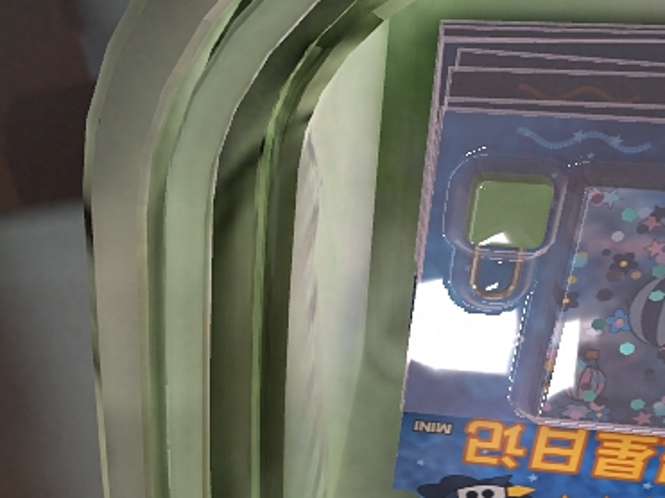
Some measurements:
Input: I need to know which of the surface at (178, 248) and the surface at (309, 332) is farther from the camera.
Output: the surface at (309, 332)
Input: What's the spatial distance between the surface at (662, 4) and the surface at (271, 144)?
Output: 19.3 centimetres
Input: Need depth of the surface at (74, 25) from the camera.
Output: 25.7 centimetres
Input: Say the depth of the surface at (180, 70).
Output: 7.6 centimetres
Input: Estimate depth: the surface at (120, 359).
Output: 9.1 centimetres
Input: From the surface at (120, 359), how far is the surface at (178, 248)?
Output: 1.7 centimetres
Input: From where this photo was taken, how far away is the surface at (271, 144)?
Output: 10.1 centimetres
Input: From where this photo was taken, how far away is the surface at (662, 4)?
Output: 24.7 centimetres
